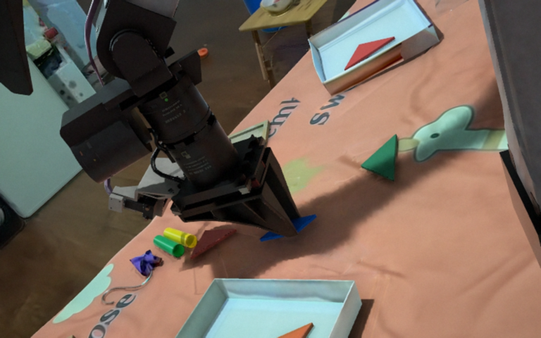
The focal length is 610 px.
Input: distance from camera to the yellow tube at (172, 234)? No need to be exact. Don't use digits.
Output: thirty inches
Input: Estimate how far the shallow square box at (330, 55) lies from the green triangle tile at (376, 164) in the physical scene. No need to be exact. Don't use digits.
Output: twelve inches
Input: Does the blue parallelogram tile at (299, 223) appear closer to the camera than the shallow square box at (330, 55) in this picture?
Output: yes
Input: Depth check: which is nearer the camera, point (56, 308) or the green triangle tile at (376, 164)?
Output: the green triangle tile at (376, 164)
Input: I want to know how far the blue parallelogram tile at (299, 223) is from the yellow tube at (172, 234). No need to be exact. Don't use digits.
Output: seven inches
